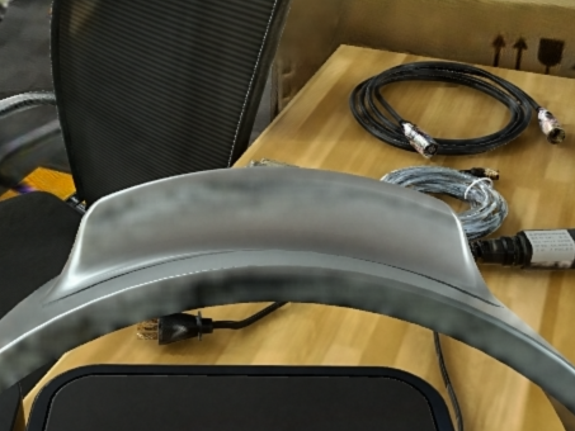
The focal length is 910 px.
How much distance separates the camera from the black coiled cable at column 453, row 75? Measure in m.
1.279
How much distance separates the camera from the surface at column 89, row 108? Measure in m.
1.358
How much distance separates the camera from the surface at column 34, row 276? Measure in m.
1.237
